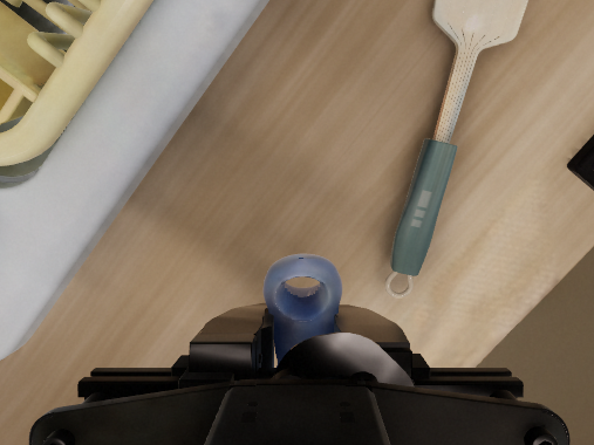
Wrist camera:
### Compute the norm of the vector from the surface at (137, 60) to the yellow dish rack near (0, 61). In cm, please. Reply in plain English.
Measured in 3D, the distance from the surface at (137, 60) to the yellow dish rack near (0, 61) is 3.3 cm.

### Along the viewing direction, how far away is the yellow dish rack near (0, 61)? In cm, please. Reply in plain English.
The yellow dish rack near (0, 61) sits 12.7 cm from the camera.

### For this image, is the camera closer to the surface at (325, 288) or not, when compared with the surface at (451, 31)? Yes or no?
yes

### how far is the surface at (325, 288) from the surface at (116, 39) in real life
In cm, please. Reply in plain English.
The actual distance between the surface at (116, 39) and the surface at (325, 288) is close to 8.3 cm.

